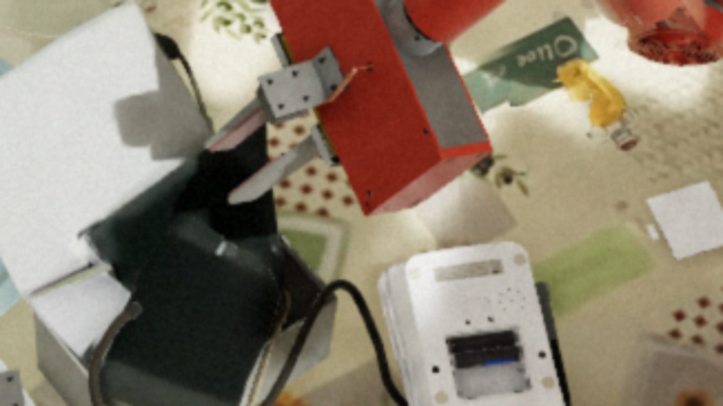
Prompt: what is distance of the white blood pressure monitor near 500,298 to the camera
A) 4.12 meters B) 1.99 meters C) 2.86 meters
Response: B

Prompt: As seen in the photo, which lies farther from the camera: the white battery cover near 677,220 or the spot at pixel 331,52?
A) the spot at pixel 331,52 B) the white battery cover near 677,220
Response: B

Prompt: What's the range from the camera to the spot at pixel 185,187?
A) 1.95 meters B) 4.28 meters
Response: A

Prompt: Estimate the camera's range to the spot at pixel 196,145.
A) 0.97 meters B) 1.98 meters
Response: B

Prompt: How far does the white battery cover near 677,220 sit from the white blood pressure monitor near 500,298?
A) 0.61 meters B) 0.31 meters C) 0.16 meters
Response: C

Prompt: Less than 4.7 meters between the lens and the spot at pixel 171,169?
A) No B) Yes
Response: B

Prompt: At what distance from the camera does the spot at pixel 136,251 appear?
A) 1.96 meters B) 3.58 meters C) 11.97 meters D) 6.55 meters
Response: A

